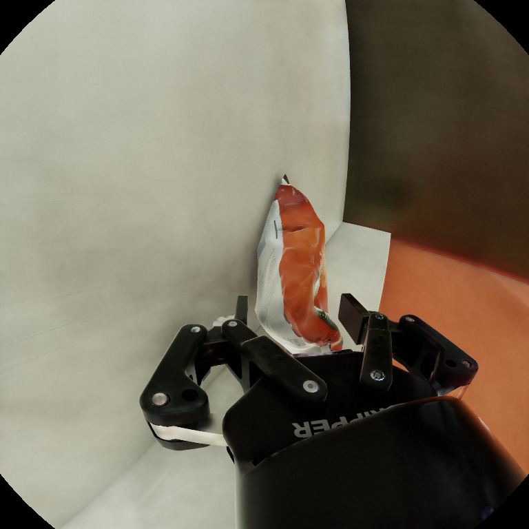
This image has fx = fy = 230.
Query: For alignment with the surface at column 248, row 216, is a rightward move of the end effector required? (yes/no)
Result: No
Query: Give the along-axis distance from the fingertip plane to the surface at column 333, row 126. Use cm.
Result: About 15.8 centimetres
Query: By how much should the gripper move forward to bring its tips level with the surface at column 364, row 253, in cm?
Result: About 17.1 centimetres
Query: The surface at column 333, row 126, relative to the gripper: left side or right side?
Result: Right
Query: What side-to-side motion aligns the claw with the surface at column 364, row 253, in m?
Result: 0.148 metres to the right
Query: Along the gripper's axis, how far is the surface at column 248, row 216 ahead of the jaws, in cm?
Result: About 0.6 centimetres
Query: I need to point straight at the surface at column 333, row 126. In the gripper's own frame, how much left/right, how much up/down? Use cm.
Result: 8.6 centimetres to the right, 18.4 centimetres up
